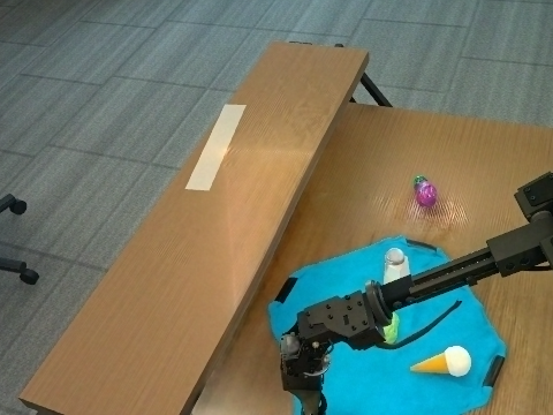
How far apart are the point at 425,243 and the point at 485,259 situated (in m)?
0.381

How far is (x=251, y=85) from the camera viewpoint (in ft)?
3.659

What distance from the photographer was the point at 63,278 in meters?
1.997

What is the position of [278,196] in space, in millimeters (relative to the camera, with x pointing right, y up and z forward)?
(3, 16, 905)

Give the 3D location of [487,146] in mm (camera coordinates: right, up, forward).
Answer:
(387, 111, 1099)

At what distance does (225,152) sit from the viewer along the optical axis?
0.993 m

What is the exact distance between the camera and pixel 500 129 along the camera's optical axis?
1.127m

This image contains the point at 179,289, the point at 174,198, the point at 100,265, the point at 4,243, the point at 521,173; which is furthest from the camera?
the point at 4,243

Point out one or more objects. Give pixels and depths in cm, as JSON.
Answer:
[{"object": "purple eggplant", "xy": [423, 186], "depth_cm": 100.7}, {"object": "ice cream cone toy", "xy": [457, 357], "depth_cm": 77.8}]

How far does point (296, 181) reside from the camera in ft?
3.024

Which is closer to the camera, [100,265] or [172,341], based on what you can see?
[172,341]

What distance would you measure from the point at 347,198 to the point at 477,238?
230mm

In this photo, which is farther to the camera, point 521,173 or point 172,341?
point 521,173

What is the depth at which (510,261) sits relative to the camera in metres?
0.560

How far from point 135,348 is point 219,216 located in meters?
0.232

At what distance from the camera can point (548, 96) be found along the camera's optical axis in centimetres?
228.5

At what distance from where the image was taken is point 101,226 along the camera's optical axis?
2.141 meters

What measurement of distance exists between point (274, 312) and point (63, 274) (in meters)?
1.302
